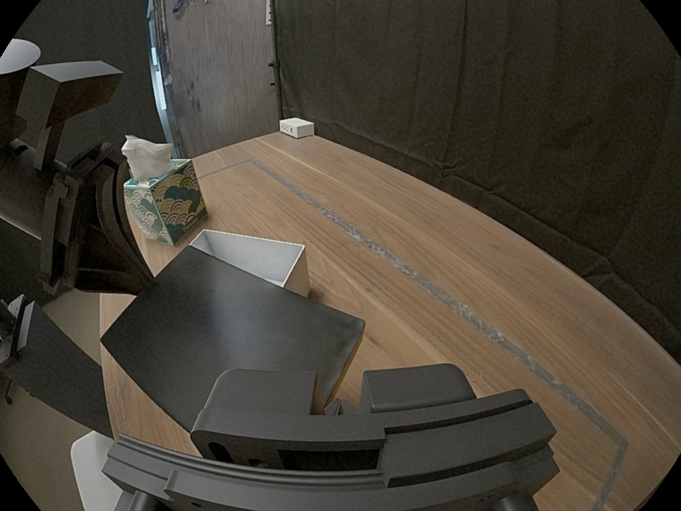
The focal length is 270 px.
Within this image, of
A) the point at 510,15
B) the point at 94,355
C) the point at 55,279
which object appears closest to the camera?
the point at 55,279

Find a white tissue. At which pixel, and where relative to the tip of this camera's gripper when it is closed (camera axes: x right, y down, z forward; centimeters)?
(139, 159), offset (-34.9, -25.4, 21.7)

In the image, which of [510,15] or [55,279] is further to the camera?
[510,15]

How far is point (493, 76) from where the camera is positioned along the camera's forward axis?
0.358 metres

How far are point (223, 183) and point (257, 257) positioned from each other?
0.380 m

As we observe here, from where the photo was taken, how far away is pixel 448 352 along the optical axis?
295 millimetres

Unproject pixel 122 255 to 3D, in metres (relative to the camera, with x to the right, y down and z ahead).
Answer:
(-0.157, 0.000, 0.152)

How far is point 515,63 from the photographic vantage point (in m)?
0.313

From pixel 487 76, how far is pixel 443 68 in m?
0.097

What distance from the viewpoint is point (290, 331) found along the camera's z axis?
159 mm

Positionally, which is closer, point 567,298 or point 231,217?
point 567,298

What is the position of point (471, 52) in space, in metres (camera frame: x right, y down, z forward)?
(0.245, -0.382, 0.367)

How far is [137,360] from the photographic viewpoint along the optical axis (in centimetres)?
13.3

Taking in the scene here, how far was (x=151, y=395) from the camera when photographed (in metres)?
0.119

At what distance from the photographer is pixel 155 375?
129 mm

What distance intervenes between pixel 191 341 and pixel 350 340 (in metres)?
0.100

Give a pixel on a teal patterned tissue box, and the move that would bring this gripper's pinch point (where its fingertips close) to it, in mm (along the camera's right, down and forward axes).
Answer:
(161, 221), offset (-322, -149, 270)

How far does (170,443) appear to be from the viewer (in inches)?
8.06

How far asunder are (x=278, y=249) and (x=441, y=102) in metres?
0.438

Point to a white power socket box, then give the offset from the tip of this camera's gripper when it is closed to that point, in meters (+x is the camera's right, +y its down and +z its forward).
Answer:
(286,128), offset (-0.195, -0.552, 0.759)
